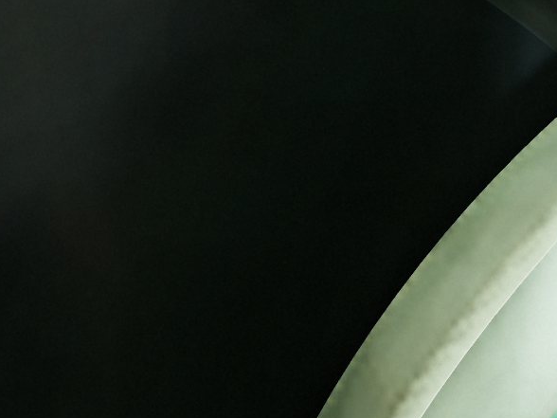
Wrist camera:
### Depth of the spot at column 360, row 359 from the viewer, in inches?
It's about 3.7 in away.

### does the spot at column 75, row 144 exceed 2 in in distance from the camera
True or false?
true

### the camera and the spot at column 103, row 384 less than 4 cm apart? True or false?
false

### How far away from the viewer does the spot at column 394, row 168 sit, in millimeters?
Its depth is about 114 mm.

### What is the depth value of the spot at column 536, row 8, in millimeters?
Close to 120 mm.

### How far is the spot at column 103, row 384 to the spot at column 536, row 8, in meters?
Around 0.061 m, point to point.

